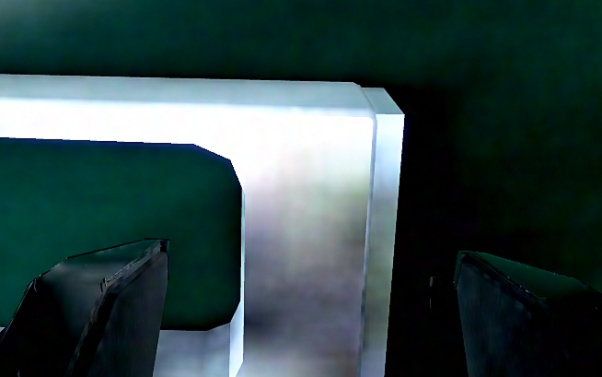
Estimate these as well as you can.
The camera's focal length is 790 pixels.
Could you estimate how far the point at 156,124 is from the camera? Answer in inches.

3.9

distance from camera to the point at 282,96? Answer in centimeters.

10.6

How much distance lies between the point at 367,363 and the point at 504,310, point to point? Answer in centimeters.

3.3

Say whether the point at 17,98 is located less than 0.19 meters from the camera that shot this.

yes

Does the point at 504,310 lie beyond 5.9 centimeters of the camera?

yes

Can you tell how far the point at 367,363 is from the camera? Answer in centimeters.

11.1

